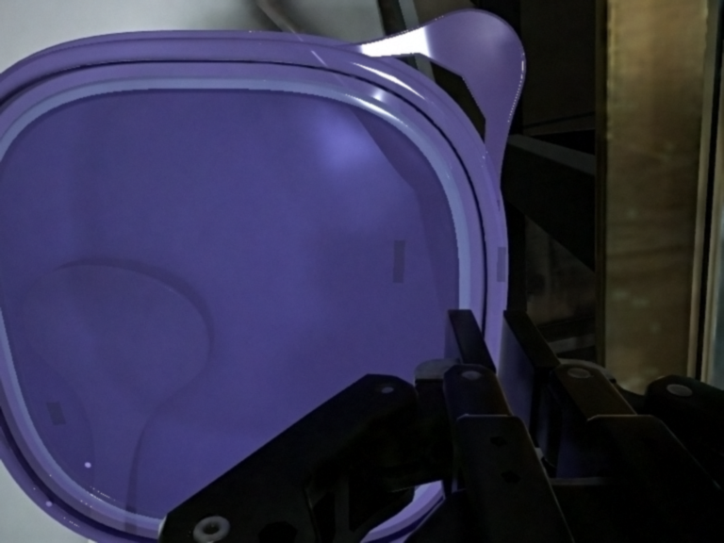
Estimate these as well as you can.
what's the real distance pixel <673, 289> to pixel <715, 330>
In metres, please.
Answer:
roughly 0.045 m
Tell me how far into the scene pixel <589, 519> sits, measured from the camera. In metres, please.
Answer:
roughly 0.086 m
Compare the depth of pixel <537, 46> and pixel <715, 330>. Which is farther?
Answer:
pixel <537, 46>
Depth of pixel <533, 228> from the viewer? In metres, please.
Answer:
roughly 1.187 m
